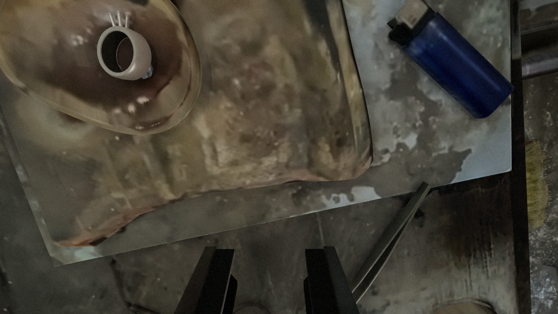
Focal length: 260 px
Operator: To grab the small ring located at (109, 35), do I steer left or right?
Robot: left
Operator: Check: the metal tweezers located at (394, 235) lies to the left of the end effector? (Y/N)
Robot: N.
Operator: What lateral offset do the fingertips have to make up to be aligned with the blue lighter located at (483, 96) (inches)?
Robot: 4.7 in to the right, more or less.
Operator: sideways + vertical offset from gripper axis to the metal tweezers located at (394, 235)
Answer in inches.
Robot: Move 3.1 in to the right and 1.1 in down.
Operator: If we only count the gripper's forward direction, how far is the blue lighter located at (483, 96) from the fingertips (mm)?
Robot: 68 mm more.
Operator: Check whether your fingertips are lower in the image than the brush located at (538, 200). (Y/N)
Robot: Y.
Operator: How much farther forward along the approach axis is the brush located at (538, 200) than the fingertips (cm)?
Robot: Still 16.0 cm.
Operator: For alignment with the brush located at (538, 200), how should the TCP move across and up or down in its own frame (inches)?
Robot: To line the gripper up with the brush located at (538, 200) in its own frame, it should move 11.2 in to the right and 2.6 in down.
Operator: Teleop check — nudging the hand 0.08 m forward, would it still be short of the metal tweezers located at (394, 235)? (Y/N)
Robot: N.
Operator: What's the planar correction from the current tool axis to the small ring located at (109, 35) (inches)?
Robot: The in-plane displacement from the gripper axis to the small ring located at (109, 35) amounts to 2.9 in to the left and 3.6 in up.
